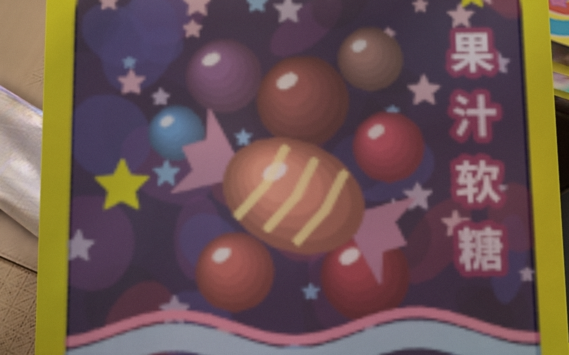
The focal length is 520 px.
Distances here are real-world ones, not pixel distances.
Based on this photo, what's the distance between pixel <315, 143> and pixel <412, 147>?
0.018 m
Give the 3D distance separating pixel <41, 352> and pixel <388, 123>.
0.076 m
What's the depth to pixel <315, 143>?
0.098 m
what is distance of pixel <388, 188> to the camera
0.097 m
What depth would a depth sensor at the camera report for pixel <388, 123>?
0.098 m
